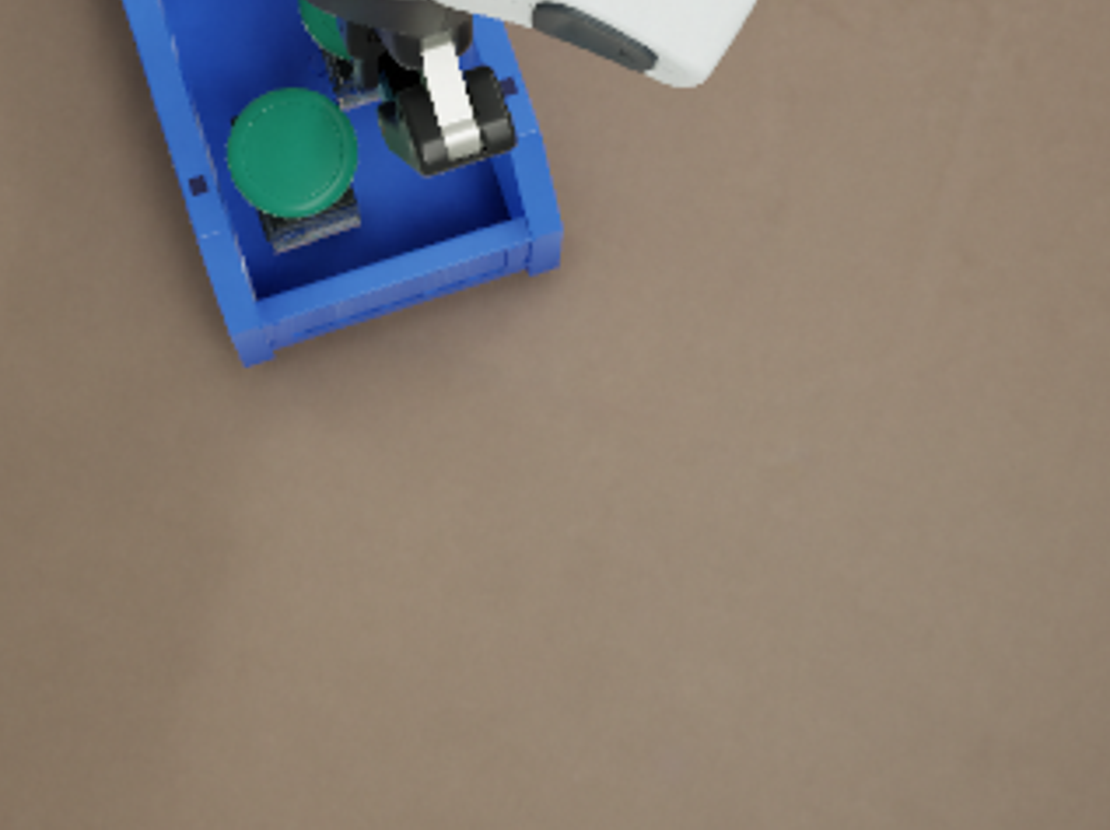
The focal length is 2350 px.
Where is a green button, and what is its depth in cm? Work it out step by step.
Location: (309, 159)
Edge pixels: (235, 186), (357, 143)
Apparent span = √((357 - 235)² + (186 - 143)²) = 129 px
Actual span ≈ 3.9 cm
Depth = focal length · actual span / apparent span = 2350 · 3.9 / 129 = 71.0 cm
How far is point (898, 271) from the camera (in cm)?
78.3
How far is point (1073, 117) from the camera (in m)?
0.789
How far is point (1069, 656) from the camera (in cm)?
76.1
